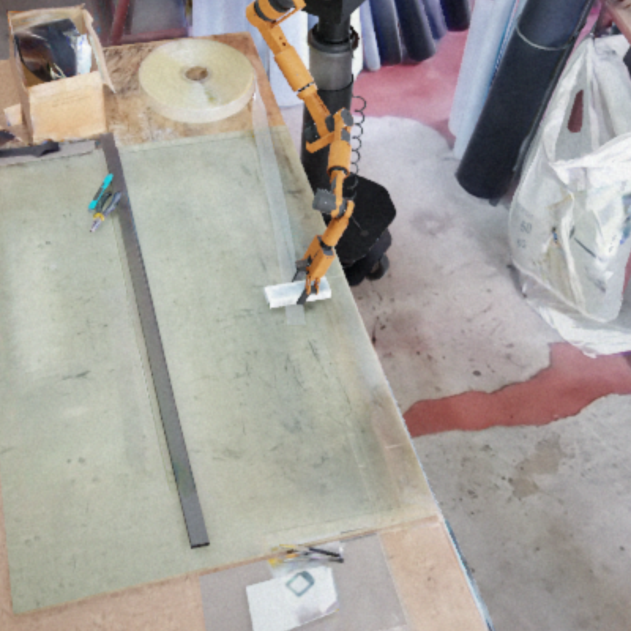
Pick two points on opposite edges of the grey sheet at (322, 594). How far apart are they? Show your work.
True span ≈ 44.3 cm
Edge pixels: (205, 624), (391, 578)
Apparent span = √((391 − 205)² + (624 − 578)²) = 192 px
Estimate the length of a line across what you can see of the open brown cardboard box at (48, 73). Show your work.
True span ≈ 31.7 cm
Edge pixels: (16, 83), (104, 58)
Apparent span = √((104 − 16)² + (83 − 58)²) = 91 px
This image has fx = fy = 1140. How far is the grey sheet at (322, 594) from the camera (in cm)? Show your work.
Depth = focal length × true span / apparent span = 1140 × 44.3 / 192 = 263.0 cm
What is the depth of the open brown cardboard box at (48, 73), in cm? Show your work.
Depth = focal length × true span / apparent span = 1140 × 31.7 / 91 = 397.1 cm
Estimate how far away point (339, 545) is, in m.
2.70
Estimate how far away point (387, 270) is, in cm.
431.3
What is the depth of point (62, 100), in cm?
360.4
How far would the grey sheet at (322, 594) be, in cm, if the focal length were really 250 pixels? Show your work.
Depth = focal length × true span / apparent span = 250 × 44.3 / 192 = 57.7 cm
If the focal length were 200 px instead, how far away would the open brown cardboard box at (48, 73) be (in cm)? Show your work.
Depth = focal length × true span / apparent span = 200 × 31.7 / 91 = 69.7 cm
